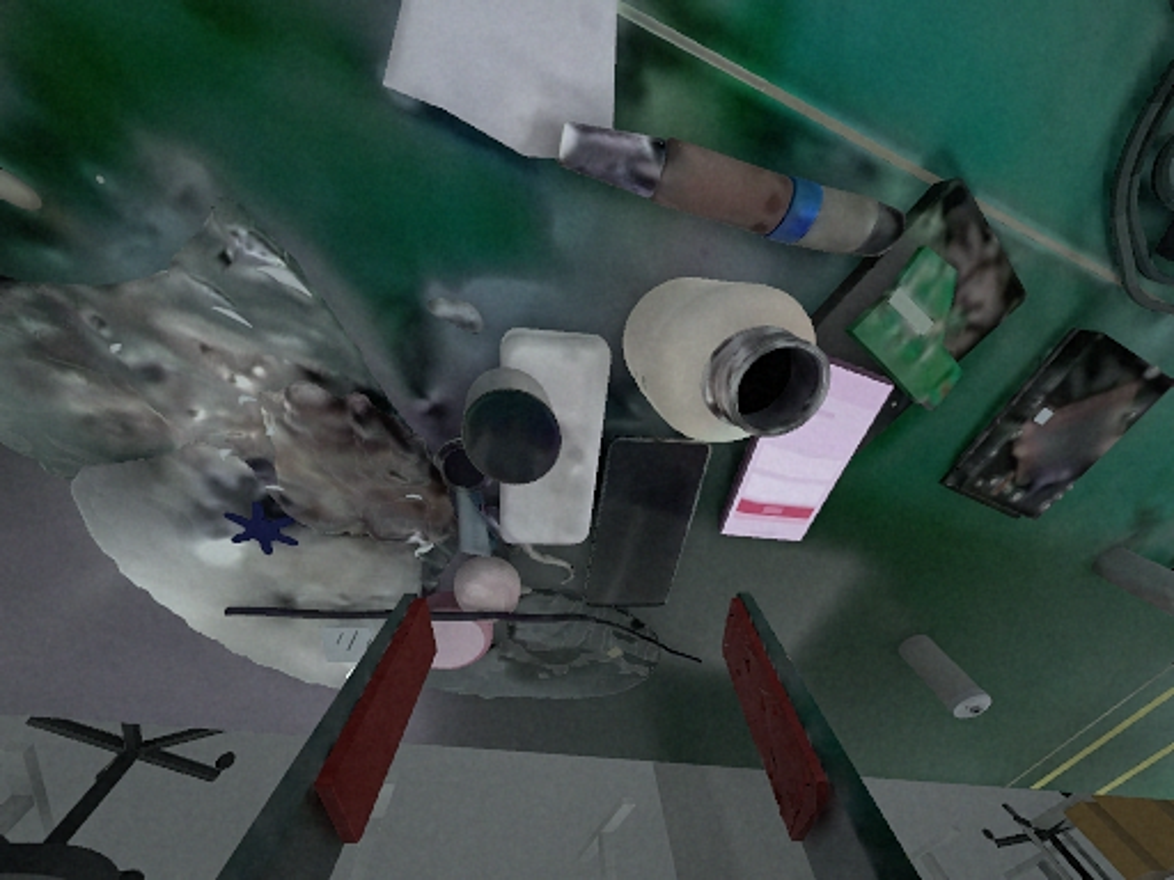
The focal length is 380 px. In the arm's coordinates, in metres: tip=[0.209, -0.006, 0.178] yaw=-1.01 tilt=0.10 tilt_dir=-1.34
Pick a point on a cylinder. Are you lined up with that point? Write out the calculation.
Cylinder: pixel (519, 436)
Spot straight below the gripper: (561, 433)
Error right in the image ≈ -0.022 m
Error up in the image ≈ 0.015 m
Image right, in the arm's axes = (cos(yaw), sin(yaw)) = (cos(-1.01), sin(-1.01)) = (0.532, -0.847)
Image up, in the arm's axes = (-sin(yaw), cos(yaw)) = (0.847, 0.532)
Move = error right × image right + error up × image up = -0.022 × (0.532, -0.847) + 0.015 × (0.847, 0.532) = (0.001, 0.027) m
Goal = tip + move = (0.209, -0.006) + (0.001, 0.027) = (0.210, 0.021) m
Distance to move = √(0.001² + 0.027²) = 0.027 m
Lined up (within 0.02 m)? 0.027 ≥ 0.02, so no
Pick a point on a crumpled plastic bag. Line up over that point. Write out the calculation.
Crumpled plastic bag: pixel (280, 466)
Spot straight below the gripper: (561, 433)
Error right in the image ≈ -0.170 m
Error up in the image ≈ -0.016 m
Image right, in the arm's axes = (cos(yaw), sin(yaw)) = (cos(-1.01), sin(-1.01)) = (0.532, -0.847)
Image up, in the arm's axes = (-sin(yaw), cos(yaw)) = (0.847, 0.532)
Move = error right × image right + error up × image up = -0.170 × (0.532, -0.847) + (-0.016) × (0.847, 0.532) = (-0.104, 0.135) m
Goal = tip + move = (0.209, -0.006) + (-0.104, 0.135) = (0.105, 0.129) m
Distance to move = √((-0.104)² + 0.135²) = 0.170 m
Lined up before the move (within 0.02 m)? 0.170 ≥ 0.02, so no
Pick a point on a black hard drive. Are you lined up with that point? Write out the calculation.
Black hard drive: pixel (977, 257)
Spot straight below the gripper: (561, 433)
Error right in the image ≈ 0.260 m
Error up in the image ≈ 0.100 m
Image right, in the arm's axes = (cos(yaw), sin(yaw)) = (cos(-1.01), sin(-1.01)) = (0.532, -0.847)
Image up, in the arm's axes = (-sin(yaw), cos(yaw)) = (0.847, 0.532)
Move = error right × image right + error up × image up = 0.260 × (0.532, -0.847) + 0.100 × (0.847, 0.532) = (0.223, -0.167) m
Goal = tip + move = (0.209, -0.006) + (0.223, -0.167) = (0.432, -0.173) m
Distance to move = √(0.223² + (-0.167)²) = 0.279 m
Lined up (within 0.02 m)? 0.279 ≥ 0.02, so no
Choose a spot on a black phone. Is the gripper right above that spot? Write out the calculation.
Black phone: pixel (652, 507)
Spot straight below the gripper: (561, 433)
Error right in the image ≈ 0.070 m
Error up in the image ≈ -0.076 m
Image right, in the arm's axes = (cos(yaw), sin(yaw)) = (cos(-1.01), sin(-1.01)) = (0.532, -0.847)
Image up, in the arm's axes = (-sin(yaw), cos(yaw)) = (0.847, 0.532)
Move = error right × image right + error up × image up = 0.070 × (0.532, -0.847) + (-0.076) × (0.847, 0.532) = (-0.027, -0.100) m
Goal = tip + move = (0.209, -0.006) + (-0.027, -0.100) = (0.182, -0.106) m
Distance to move = √((-0.027)² + (-0.100)²) = 0.104 m
Lined up (within 0.02 m)? 0.104 ≥ 0.02, so no
